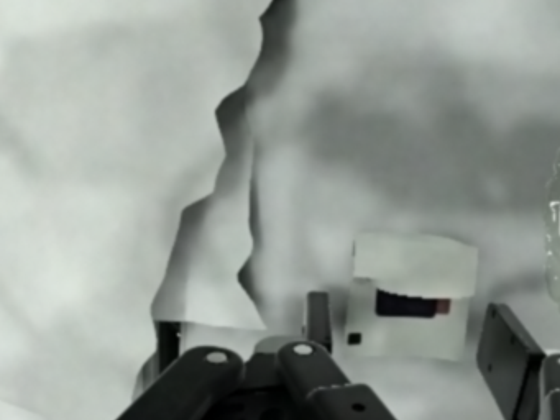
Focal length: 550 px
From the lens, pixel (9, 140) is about 16 centimetres away.
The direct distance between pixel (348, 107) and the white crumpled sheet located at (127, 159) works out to 6 centimetres.
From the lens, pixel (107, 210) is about 15 centimetres away.
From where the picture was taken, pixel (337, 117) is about 16 centimetres away.
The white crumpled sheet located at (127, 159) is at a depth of 15 centimetres.
